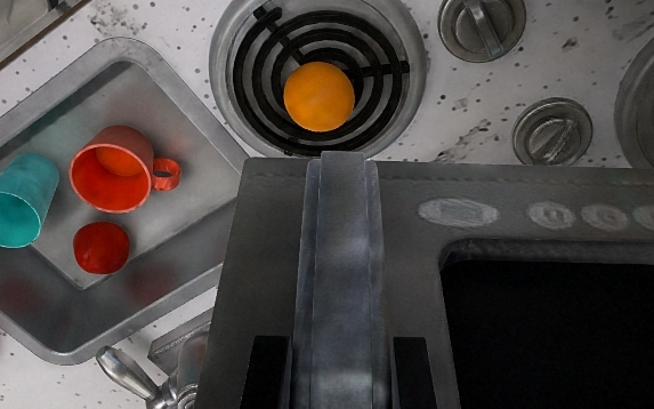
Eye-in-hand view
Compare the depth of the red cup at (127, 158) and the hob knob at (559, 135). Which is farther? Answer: the red cup
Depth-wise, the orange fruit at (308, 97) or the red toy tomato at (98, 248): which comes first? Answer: the orange fruit
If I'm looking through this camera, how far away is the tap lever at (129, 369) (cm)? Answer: about 58.3 cm
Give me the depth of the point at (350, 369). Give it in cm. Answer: about 14.2 cm
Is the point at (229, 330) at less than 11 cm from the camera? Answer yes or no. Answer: no
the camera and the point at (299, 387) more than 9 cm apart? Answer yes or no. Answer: yes
